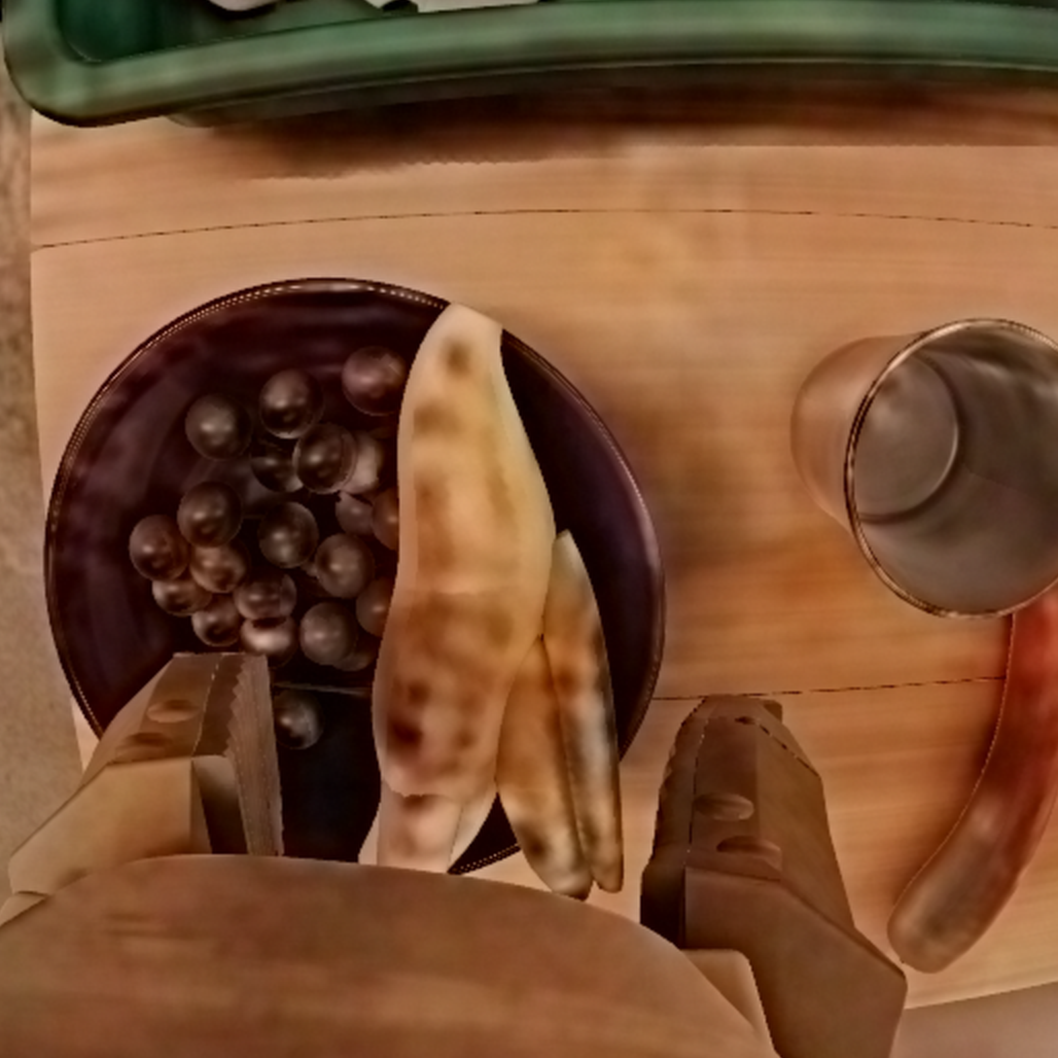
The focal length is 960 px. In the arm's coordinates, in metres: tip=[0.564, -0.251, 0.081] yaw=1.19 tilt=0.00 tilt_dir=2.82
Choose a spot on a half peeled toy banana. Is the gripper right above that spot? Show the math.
Half peeled toy banana: pixel (482, 591)
Spot straight below the gripper: (493, 690)
Error right in the image ≈ -0.002 m
Error up in the image ≈ 0.023 m
Image right, in the arm's axes = (cos(yaw), sin(yaw)) = (cos(1.19), sin(1.19)) = (0.372, 0.928)
Image up, in the arm's axes = (-sin(yaw), cos(yaw)) = (-0.928, 0.372)
Move = error right × image right + error up × image up = -0.002 × (0.372, 0.928) + 0.023 × (-0.928, 0.372) = (-0.022, 0.007) m
Target = tip + move = (0.564, -0.251) + (-0.022, 0.007) = (0.542, -0.244) m
Length of the move = √((-0.022)² + 0.007²) = 0.023 m
Lined up (within 0.02 m)? 0.023 ≥ 0.02, so no
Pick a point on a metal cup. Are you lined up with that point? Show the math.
Metal cup: pixel (956, 530)
Spot straight below the gripper: (493, 690)
Error right in the image ≈ 0.132 m
Error up in the image ≈ 0.023 m
Image right, in the arm's axes = (cos(yaw), sin(yaw)) = (cos(1.19), sin(1.19)) = (0.372, 0.928)
Image up, in the arm's axes = (-sin(yaw), cos(yaw)) = (-0.928, 0.372)
Move = error right × image right + error up × image up = 0.132 × (0.372, 0.928) + 0.023 × (-0.928, 0.372) = (0.028, 0.131) m
Target = tip + move = (0.564, -0.251) + (0.028, 0.131) = (0.592, -0.120) m
Length of the move = √(0.028² + 0.131²) = 0.134 m
Lined up (within 0.02 m)? 0.134 ≥ 0.02, so no
